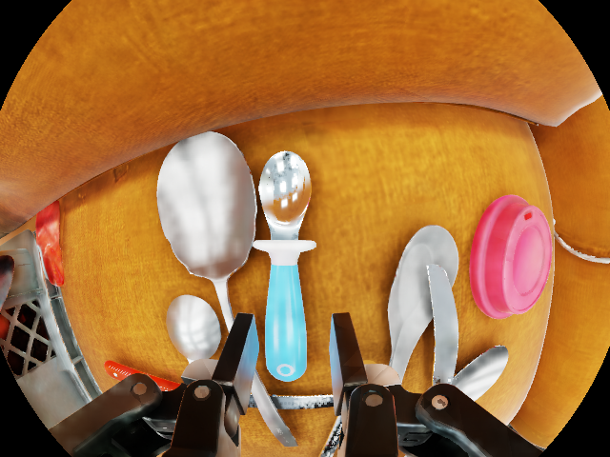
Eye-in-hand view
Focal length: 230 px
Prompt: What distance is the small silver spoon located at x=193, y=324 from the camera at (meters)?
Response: roughly 0.115 meters

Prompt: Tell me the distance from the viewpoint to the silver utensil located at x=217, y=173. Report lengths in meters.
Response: roughly 0.120 meters

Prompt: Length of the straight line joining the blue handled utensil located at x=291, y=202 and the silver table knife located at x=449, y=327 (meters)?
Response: roughly 0.122 meters

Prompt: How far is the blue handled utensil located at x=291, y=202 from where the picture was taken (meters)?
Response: roughly 0.121 meters

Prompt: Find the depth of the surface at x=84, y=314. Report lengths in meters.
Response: roughly 0.122 meters

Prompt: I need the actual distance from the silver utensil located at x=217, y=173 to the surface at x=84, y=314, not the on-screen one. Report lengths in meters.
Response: roughly 0.185 meters

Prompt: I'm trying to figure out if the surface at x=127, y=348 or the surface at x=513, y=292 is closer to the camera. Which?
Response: the surface at x=513, y=292

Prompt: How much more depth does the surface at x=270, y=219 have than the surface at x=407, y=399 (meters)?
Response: roughly 0.071 meters

